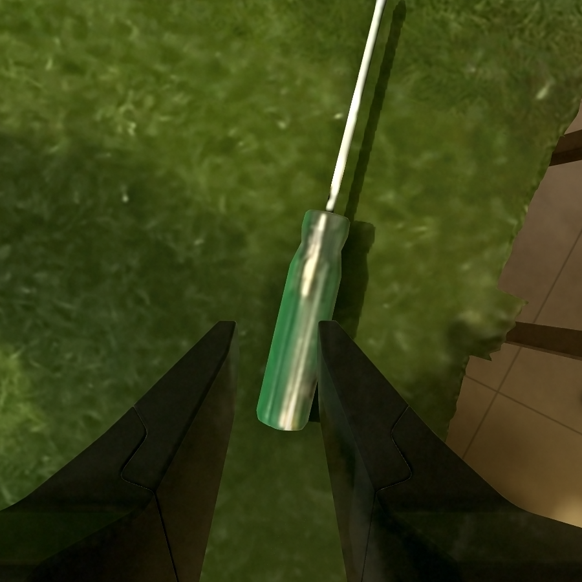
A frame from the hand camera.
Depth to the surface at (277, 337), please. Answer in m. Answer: I'd estimate 0.193 m.
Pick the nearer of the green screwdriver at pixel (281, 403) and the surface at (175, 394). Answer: The surface at (175, 394) is in front.
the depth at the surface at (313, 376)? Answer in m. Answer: Around 0.193 m.
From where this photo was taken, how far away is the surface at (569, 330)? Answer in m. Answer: Around 0.541 m.
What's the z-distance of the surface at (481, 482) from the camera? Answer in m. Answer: It's 0.061 m away.
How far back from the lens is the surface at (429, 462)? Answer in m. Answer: 0.064 m from the camera.
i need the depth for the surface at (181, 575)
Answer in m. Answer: Approximately 0.073 m.
